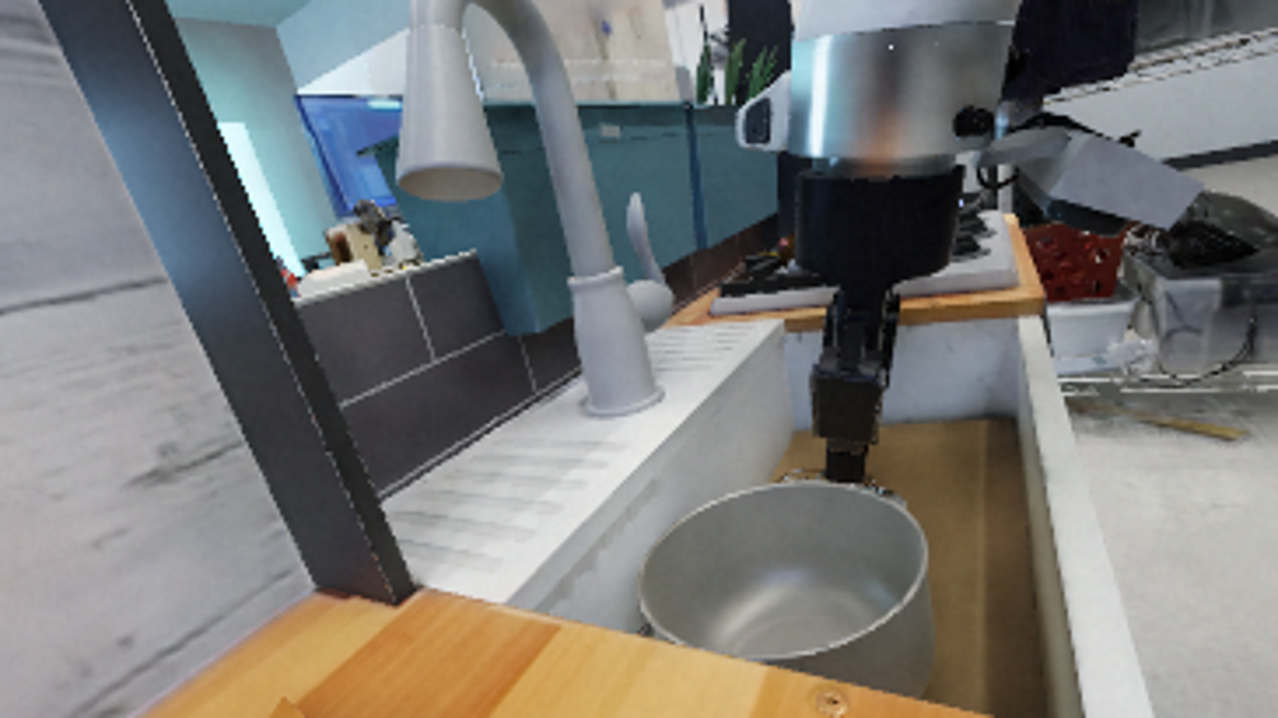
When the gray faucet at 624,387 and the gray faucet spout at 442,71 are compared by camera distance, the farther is the gray faucet.
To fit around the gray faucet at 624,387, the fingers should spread 3.7cm.
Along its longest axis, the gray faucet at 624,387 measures 7.6cm.
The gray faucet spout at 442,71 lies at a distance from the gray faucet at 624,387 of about 16.8cm.
